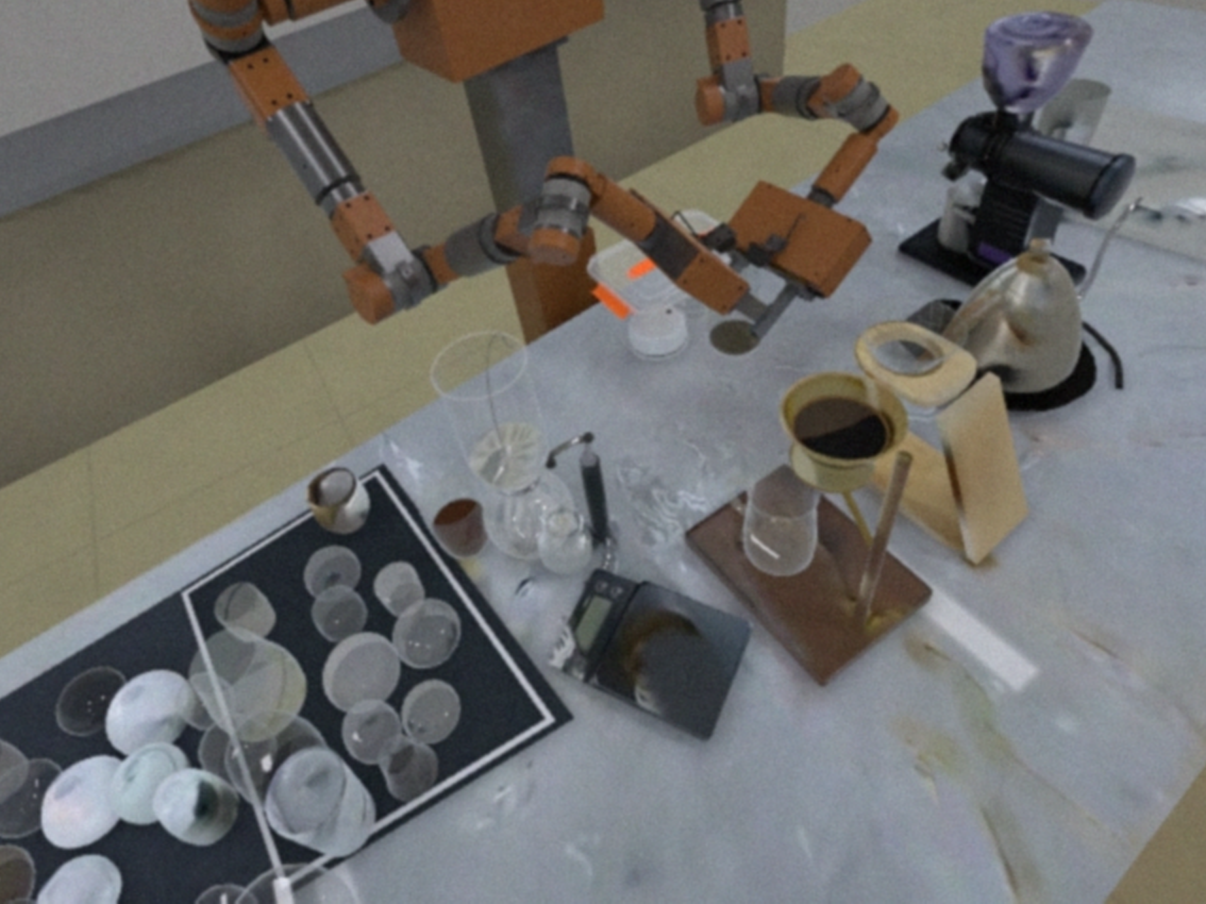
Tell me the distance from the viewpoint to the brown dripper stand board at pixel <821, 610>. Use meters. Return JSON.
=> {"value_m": 0.753}
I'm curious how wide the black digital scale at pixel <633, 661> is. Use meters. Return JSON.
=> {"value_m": 0.128}
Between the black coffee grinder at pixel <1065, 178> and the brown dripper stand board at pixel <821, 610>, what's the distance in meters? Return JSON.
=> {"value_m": 0.649}
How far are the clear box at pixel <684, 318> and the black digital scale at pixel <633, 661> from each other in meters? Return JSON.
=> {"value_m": 0.486}
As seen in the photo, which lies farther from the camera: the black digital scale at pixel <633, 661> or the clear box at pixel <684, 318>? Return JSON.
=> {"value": "clear box"}
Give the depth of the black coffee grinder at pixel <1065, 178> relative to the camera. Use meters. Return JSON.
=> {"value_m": 0.924}
